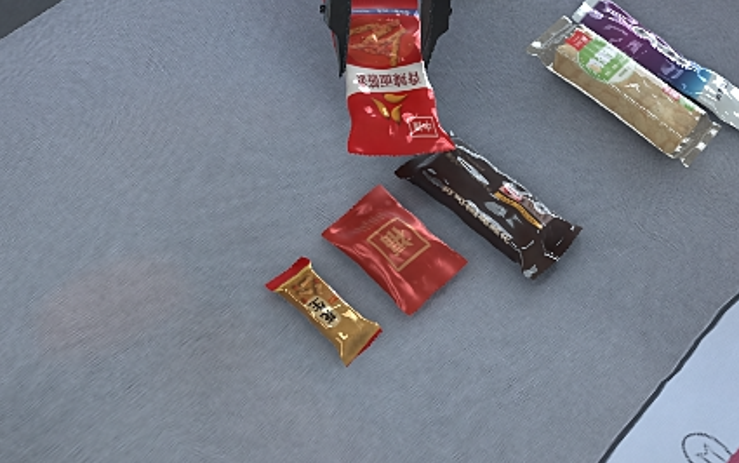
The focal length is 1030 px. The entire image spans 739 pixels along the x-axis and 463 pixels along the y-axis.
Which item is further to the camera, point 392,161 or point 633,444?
point 392,161

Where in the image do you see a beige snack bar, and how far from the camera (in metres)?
[635, 96], 0.715 metres

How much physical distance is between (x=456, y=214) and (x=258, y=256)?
0.432ft

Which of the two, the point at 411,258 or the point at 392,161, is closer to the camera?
the point at 411,258

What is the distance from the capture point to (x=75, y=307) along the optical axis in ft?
1.958

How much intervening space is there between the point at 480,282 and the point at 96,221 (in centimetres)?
23.7

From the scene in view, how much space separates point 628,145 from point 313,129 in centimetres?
23.0

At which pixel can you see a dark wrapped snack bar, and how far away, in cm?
(503, 228), 65.4 cm

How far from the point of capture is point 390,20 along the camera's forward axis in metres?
0.651

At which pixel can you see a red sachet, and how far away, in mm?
(419, 274), 634 mm

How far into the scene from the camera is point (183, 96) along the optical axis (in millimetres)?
685

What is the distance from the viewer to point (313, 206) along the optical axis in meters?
0.657

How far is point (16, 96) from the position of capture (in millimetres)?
667

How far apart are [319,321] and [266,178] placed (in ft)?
0.360

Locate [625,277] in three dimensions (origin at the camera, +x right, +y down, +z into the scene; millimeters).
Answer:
(168, 30, 666)

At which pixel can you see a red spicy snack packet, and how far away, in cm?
(381, 103), 61.4 cm

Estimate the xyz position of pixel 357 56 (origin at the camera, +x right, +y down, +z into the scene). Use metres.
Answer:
(-0.007, -0.108, 0.632)

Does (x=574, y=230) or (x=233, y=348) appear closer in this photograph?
(x=233, y=348)

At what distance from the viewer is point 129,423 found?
56.7 cm

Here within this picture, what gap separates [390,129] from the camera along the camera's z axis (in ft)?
1.992

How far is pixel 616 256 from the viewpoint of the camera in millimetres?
675
